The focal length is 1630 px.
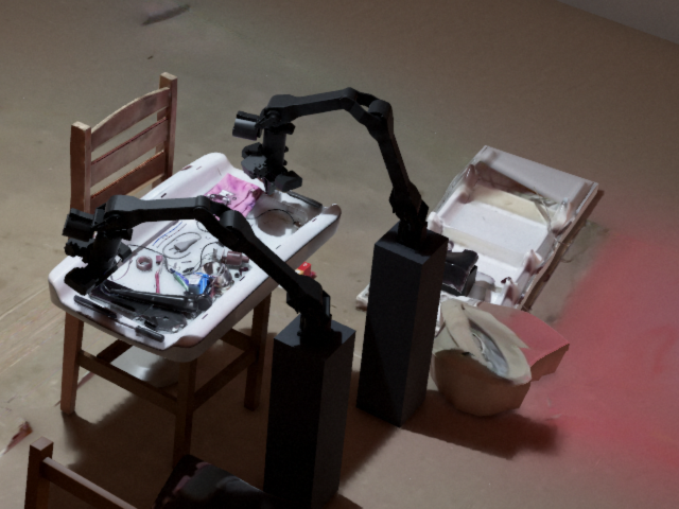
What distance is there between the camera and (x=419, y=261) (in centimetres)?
408.7

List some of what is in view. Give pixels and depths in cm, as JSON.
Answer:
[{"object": "wooden chair", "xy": [251, 402], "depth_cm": 438.9}, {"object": "pink cloth", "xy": [228, 183], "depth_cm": 424.8}]

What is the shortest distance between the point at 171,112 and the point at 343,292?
1025 mm

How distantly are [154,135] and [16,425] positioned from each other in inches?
33.29

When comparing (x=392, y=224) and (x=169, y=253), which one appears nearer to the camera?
(x=169, y=253)

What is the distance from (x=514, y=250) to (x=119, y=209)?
183.2cm

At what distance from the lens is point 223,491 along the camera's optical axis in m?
3.79

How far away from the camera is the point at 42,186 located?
519.2 cm

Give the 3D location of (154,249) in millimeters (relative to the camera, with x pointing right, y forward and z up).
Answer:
(-456, 4037, 12)

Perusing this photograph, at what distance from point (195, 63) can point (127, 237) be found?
7.995ft

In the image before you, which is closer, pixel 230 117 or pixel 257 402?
pixel 257 402

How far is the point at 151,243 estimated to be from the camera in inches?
159.71

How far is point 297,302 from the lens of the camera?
12.234 feet

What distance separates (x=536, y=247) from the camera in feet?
16.77

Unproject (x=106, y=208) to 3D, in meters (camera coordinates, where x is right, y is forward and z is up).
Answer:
(-0.512, 3.604, 0.102)

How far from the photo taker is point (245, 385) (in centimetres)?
449.1

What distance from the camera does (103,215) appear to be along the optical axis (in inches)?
143.12

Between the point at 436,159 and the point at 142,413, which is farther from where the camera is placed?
the point at 436,159
